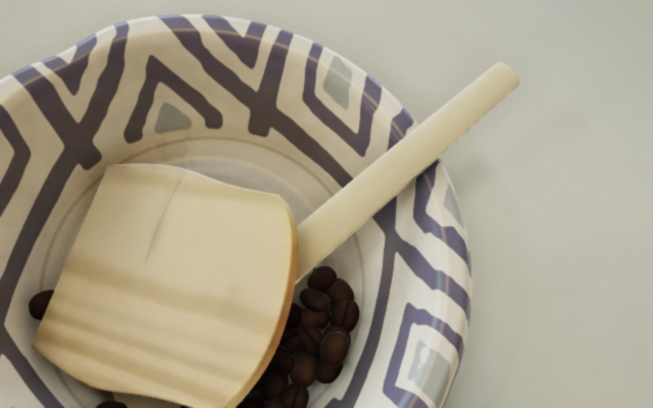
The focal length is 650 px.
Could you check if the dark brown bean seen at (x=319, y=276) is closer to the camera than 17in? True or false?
true

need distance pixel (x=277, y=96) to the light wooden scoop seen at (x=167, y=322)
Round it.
approximately 3in

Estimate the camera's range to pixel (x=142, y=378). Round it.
approximately 7in

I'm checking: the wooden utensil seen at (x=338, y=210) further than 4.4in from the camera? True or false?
true

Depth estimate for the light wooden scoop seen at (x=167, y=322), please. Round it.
approximately 7in

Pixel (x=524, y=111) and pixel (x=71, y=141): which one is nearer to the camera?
pixel (x=71, y=141)

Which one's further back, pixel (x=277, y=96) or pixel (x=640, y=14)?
pixel (x=640, y=14)

